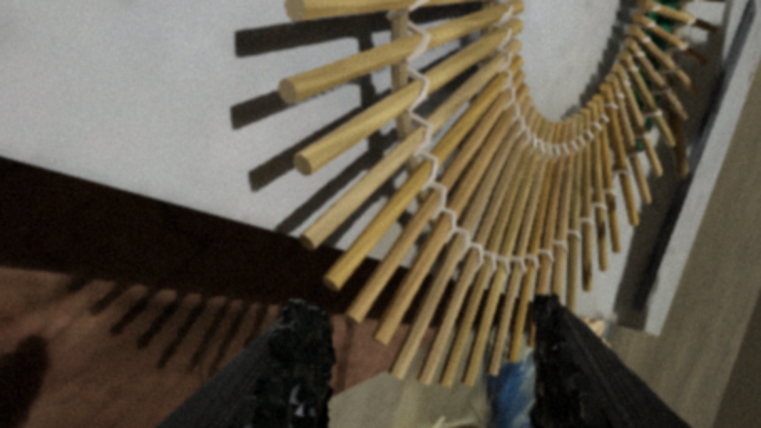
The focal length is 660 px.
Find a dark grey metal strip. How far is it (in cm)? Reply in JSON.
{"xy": [654, 256], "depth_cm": 48.9}
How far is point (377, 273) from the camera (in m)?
0.18
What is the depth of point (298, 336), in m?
0.08
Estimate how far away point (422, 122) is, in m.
0.18
